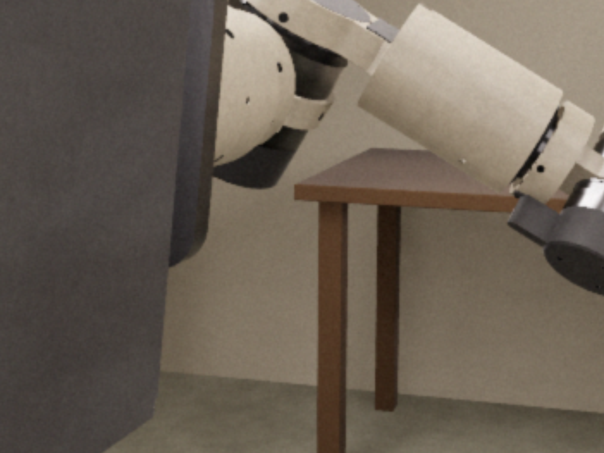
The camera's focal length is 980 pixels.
Distance from camera to pixel (x=116, y=233): does it exceed 1m? Answer yes or no. Answer: No.
Need depth of pixel (x=67, y=445) from the camera. Report lengths in m. Digits only. Answer: 0.494
So how far away from us is pixel (x=16, y=45) in this picture, in m? Digits only. Answer: 0.400
Work out whether pixel (x=33, y=183) or pixel (x=162, y=140) is the more distant one. Answer: pixel (x=162, y=140)
How far into the scene is pixel (x=419, y=100), counting from the camera, in m? Digits only. Answer: 0.733
Where along the depth axis is pixel (x=0, y=362), counting from the camera, in m? Digits only. Answer: 0.435
Checking: how far is pixel (x=67, y=445) from pixel (x=16, y=45), in m? Digits only. Answer: 0.196
